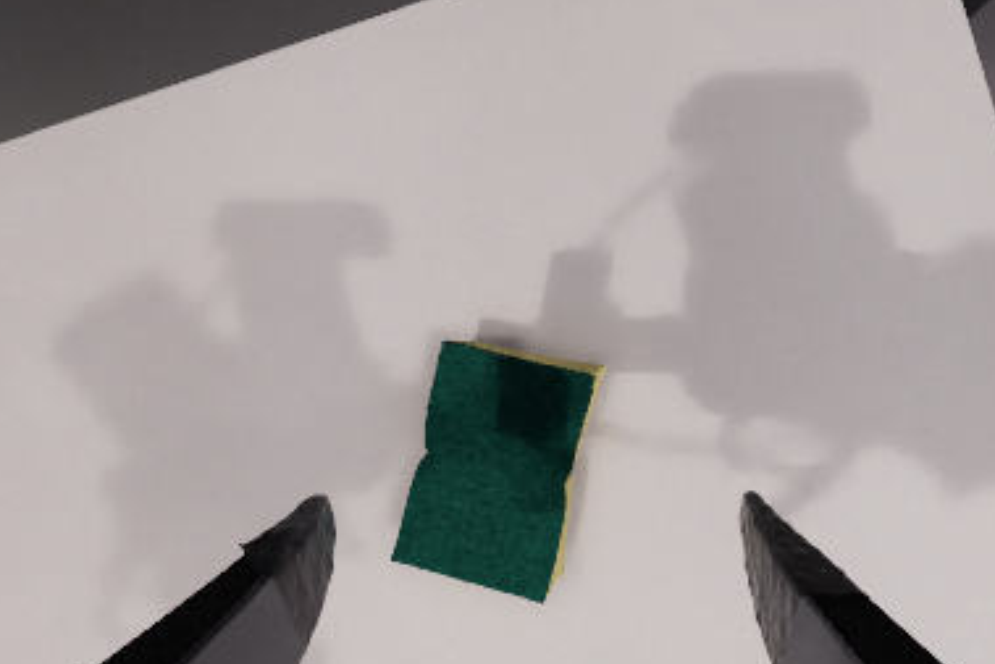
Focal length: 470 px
Would you say pixel (799,242) is less than 100 millimetres from the gripper's fingertips?
a) Yes
b) No
b) No
you need to point at pixel (40,137) - up or down in your camera picture?
a) down
b) up
b) up
From the wrist camera view, how far is pixel (626,108) from the fingertips?
a) 127 millimetres
b) 201 millimetres
b) 201 millimetres
What is the forward (approach-axis) distance from the jaw tips to pixel (40,137)?
a) 205 millimetres
b) 78 millimetres
c) 48 millimetres
d) 126 millimetres
a) 205 millimetres
For alignment with pixel (40,137), what lateral step should the arm take?
a) 285 millimetres right
b) 285 millimetres left
b) 285 millimetres left
